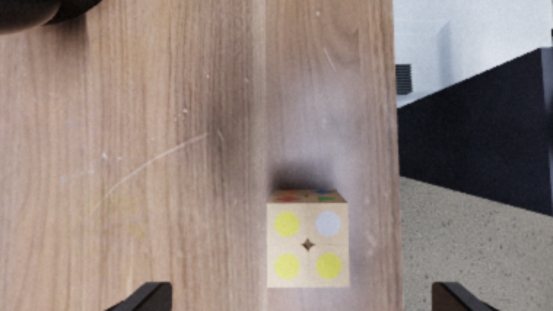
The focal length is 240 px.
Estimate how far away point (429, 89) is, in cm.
72.0
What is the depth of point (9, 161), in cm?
19.8
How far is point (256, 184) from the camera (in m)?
0.196
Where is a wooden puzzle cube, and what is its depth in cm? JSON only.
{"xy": [317, 228], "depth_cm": 14.6}
